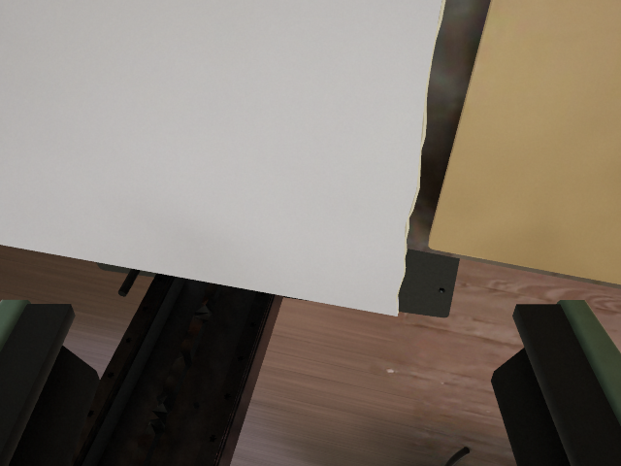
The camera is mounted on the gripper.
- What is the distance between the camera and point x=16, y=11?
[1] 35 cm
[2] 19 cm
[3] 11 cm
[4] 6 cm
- [3] 11 cm
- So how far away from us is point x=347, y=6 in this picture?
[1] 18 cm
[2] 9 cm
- [2] 9 cm
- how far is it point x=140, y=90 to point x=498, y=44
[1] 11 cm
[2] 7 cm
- [2] 7 cm
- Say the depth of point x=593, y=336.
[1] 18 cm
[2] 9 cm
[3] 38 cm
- [2] 9 cm
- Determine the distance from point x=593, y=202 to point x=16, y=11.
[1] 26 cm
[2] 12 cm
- [2] 12 cm
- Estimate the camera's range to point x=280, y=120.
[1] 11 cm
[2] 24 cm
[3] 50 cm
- [1] 11 cm
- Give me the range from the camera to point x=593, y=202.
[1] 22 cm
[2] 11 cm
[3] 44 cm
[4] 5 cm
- [2] 11 cm
